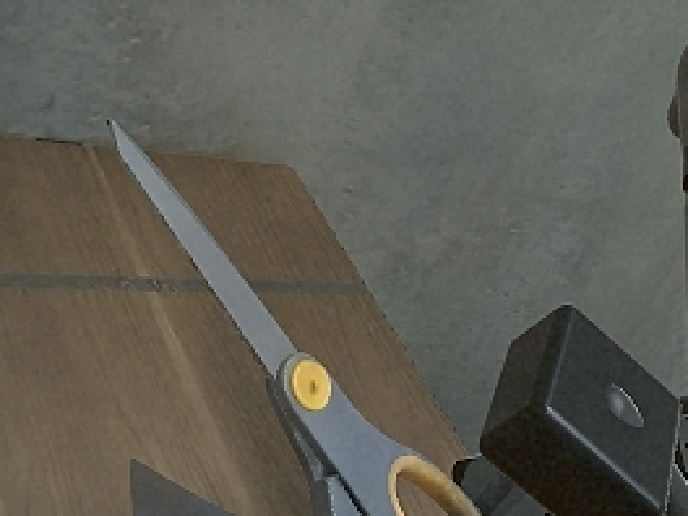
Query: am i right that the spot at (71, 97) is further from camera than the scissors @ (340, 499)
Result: yes
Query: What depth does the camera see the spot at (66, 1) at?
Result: 119cm
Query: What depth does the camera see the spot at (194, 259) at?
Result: 38cm
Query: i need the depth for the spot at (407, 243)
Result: 151cm
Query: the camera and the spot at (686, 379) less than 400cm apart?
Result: yes
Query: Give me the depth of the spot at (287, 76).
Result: 132cm
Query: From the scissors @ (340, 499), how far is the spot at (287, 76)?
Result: 97cm
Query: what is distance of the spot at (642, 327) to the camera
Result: 177cm
